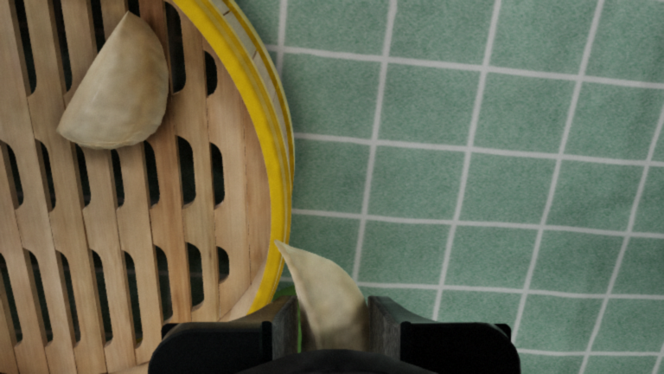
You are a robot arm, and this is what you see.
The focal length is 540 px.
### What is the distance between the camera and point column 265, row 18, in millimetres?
I'd estimate 235 millimetres.

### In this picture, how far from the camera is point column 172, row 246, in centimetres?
24.1 centimetres, roughly.

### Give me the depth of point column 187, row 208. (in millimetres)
Around 235 millimetres.

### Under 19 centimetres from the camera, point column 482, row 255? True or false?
false

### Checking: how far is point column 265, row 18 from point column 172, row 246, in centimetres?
Roughly 10.8 centimetres in a straight line.

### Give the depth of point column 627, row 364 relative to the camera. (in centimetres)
32.0 centimetres or so.

